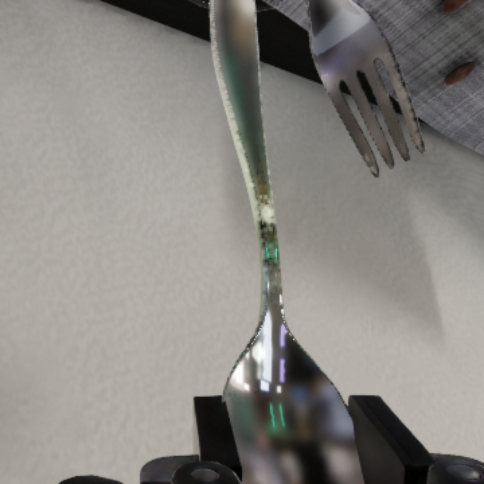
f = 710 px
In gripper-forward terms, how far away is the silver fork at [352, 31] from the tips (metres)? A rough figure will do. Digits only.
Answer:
0.09
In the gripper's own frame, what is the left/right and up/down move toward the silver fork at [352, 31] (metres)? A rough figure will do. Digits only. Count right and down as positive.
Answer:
0.03, -0.10
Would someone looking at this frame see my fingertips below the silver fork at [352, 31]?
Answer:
yes
